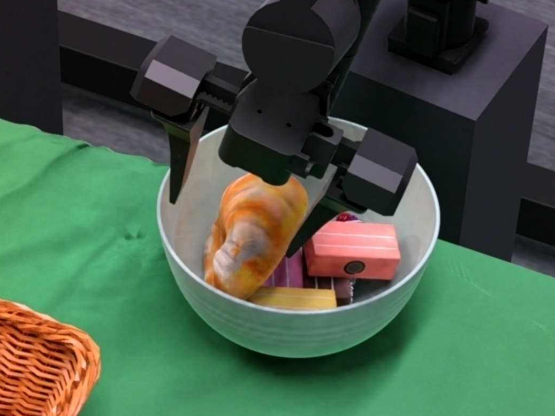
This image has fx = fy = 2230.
how far away is the reddish pink cake @ column 365, row 242 from the camera in this shot
(Unit: m)
Its depth is about 1.59 m.
Please tell me the depth of the spot at pixel column 70, row 414 as seen from the camera. (Unit: m)
Roughly 1.43 m from the viewpoint.
Between the spot at pixel column 91, row 91 and the reddish pink cake @ column 365, row 242, what's the distance, in m?
I get 1.20 m.
